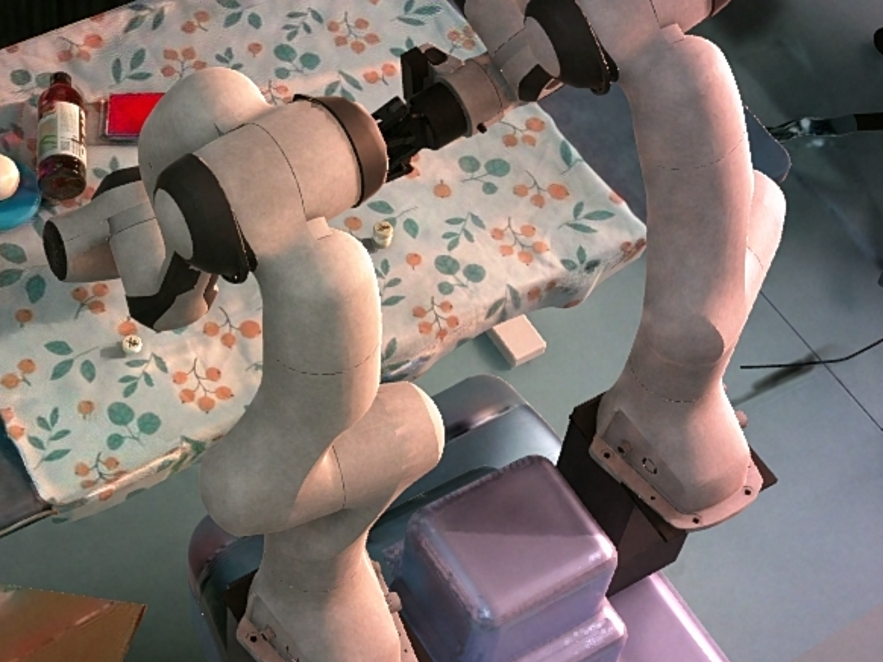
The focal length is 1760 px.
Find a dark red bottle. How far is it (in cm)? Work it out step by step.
Pixel: (58, 111)
Edges: (38, 140), (84, 140)
Size in pixels = 84 - 38 = 46 px
Real size ~ 6.1 cm
Depth = focal length * real size / size in pixels = 1760 * 6.1 / 46 = 233.4 cm
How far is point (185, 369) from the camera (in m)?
2.225
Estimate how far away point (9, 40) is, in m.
2.799
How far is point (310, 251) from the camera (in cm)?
154.3
